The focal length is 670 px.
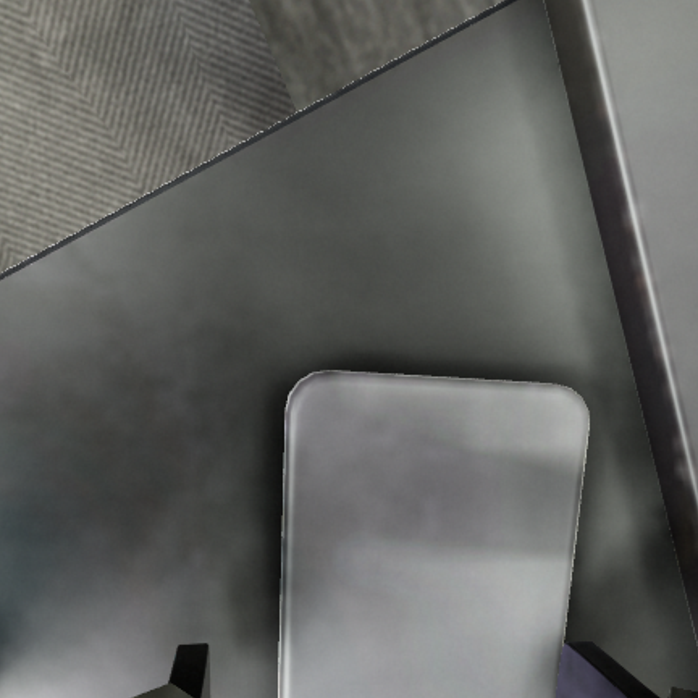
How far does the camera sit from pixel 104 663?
15.1 centimetres

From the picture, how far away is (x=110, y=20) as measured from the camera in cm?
87.6

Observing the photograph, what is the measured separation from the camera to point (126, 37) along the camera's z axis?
34.56 inches

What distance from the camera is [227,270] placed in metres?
0.16

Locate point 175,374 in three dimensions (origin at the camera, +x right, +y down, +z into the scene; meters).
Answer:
(-0.041, 0.008, 0.156)

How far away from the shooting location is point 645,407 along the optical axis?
166mm

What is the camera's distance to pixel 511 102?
0.17 metres

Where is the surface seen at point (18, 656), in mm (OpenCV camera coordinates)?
(-84, 77, 148)

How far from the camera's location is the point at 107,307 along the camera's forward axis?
0.15 meters

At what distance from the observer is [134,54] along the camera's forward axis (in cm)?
87.9

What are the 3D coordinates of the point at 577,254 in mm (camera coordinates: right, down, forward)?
(51, -17, 169)

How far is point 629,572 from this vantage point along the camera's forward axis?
0.558ft
